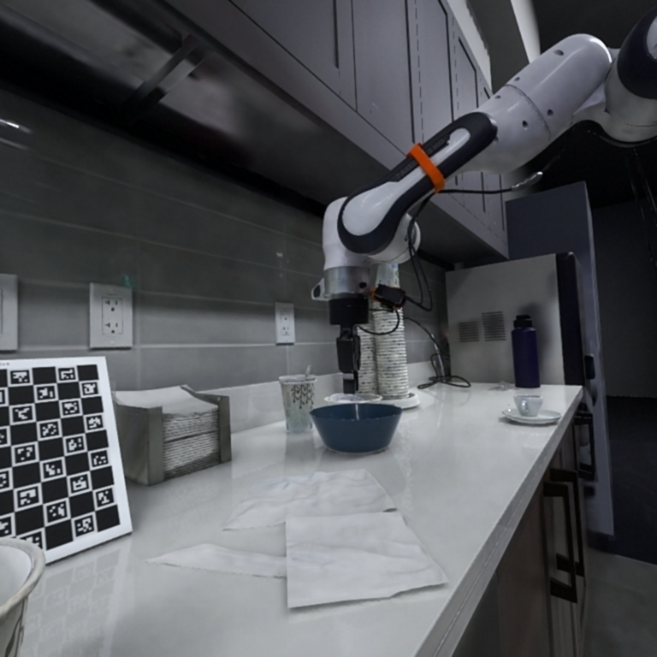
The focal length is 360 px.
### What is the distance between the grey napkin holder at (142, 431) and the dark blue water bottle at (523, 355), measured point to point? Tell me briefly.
Somewhere around 53.5 inches.

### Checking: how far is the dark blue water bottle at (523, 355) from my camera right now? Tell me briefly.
Its depth is about 55.3 inches.

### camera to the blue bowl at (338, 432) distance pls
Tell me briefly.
I'd estimate 24.1 inches.

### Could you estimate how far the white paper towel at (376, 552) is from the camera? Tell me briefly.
It's roughly 12.6 inches from the lens.

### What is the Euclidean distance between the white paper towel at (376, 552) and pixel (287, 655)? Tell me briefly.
I'd say 4.8 inches.

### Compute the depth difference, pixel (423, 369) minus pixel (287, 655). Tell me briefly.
About 57.0 inches.

